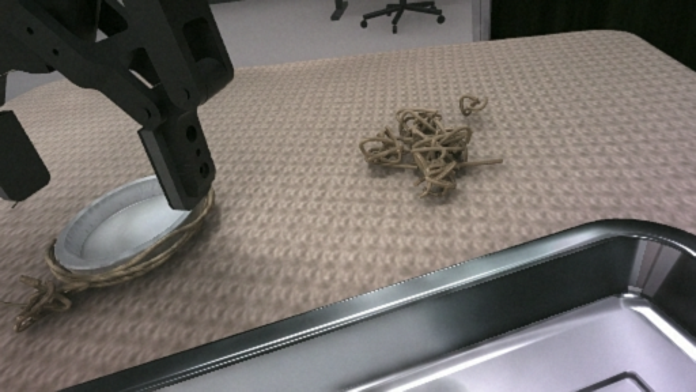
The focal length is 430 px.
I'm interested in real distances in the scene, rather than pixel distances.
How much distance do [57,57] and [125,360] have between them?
4.02 inches

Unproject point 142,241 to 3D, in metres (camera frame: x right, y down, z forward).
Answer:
(-0.095, 0.021, 0.196)

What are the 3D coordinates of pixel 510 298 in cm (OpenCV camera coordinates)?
(5.0, 3.2, 13.1)

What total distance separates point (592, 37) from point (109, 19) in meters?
0.368

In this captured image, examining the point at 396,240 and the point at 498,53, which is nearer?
the point at 396,240

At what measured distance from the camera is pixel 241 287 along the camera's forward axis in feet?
0.551

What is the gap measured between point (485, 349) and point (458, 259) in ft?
0.137

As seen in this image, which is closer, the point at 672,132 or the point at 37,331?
the point at 37,331

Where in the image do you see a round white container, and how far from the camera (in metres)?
(136,223), 0.208 metres

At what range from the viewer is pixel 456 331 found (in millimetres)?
129

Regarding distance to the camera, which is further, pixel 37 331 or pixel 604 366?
pixel 37 331

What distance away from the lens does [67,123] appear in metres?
0.356

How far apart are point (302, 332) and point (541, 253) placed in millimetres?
77

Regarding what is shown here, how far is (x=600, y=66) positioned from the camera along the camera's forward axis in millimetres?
308

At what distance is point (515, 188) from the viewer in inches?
7.83

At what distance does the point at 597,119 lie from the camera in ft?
0.799

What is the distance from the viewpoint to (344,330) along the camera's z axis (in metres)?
0.121

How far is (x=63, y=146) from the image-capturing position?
0.314 m
